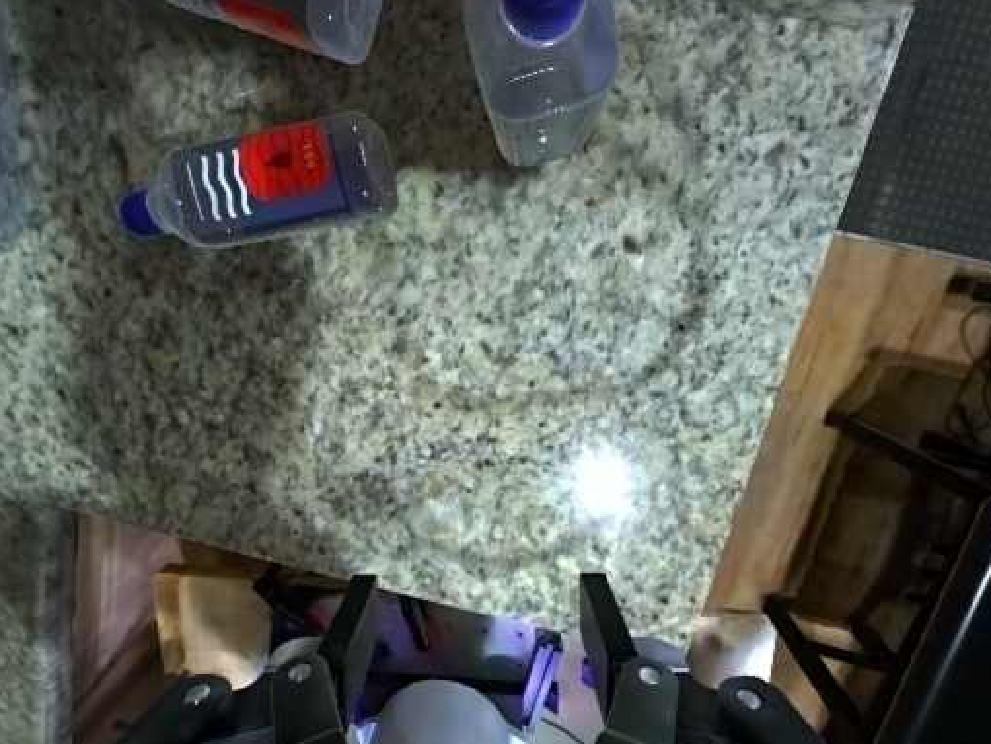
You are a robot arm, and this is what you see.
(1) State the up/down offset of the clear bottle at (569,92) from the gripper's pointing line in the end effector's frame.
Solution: up by 0.174 meters
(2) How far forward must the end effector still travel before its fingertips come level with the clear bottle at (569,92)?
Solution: 0.072 meters
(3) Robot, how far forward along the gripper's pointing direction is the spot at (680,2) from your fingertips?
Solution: 0.195 meters
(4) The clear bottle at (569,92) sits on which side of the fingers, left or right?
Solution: right
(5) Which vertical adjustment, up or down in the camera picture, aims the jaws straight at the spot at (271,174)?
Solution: up
